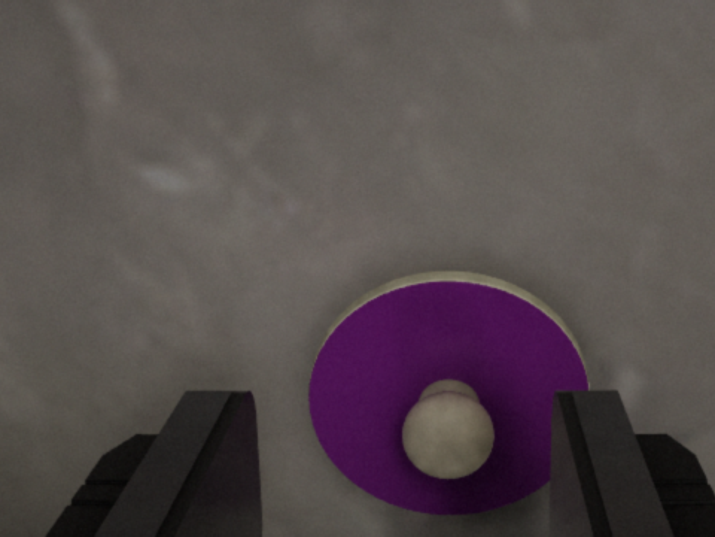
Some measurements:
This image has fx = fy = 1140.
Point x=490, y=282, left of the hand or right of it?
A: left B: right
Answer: B
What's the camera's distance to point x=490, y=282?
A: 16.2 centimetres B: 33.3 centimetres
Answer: A
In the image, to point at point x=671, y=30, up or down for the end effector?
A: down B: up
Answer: B
